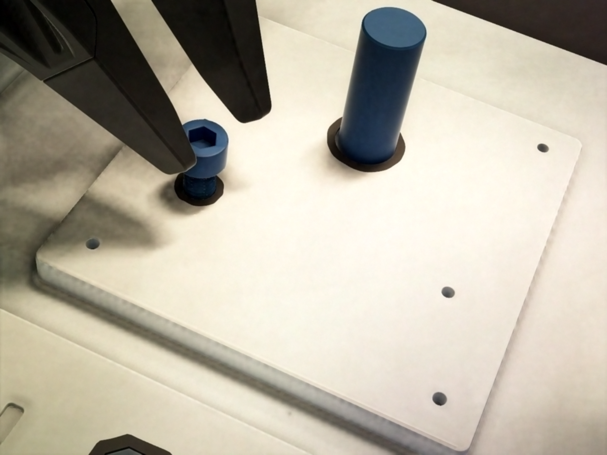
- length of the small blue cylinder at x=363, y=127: 1.7 in
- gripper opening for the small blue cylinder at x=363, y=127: 0.6 in
